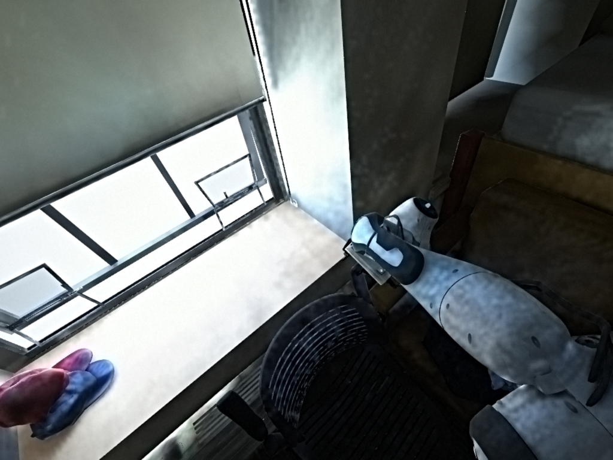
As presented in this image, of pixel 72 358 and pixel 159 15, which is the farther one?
pixel 72 358

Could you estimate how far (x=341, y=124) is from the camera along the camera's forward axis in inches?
31.08

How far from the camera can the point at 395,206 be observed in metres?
1.201

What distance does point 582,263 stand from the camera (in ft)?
3.137

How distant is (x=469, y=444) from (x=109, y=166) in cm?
180.3

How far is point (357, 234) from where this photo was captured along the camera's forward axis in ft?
1.993

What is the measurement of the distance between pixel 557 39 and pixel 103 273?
271.4cm

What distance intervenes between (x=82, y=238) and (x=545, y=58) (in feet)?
8.695

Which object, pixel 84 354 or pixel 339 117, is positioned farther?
pixel 84 354

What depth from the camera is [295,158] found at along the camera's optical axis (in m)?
1.119

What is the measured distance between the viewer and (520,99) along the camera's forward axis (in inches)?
40.27

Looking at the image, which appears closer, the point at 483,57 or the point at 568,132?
the point at 568,132

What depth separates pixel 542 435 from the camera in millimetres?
265

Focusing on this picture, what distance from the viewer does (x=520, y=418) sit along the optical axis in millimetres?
283

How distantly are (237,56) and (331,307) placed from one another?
2.770 ft

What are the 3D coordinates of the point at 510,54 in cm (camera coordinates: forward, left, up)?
(181.2, -134.2, 114.9)

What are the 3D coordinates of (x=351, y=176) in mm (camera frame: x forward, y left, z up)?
(898, -145, 174)
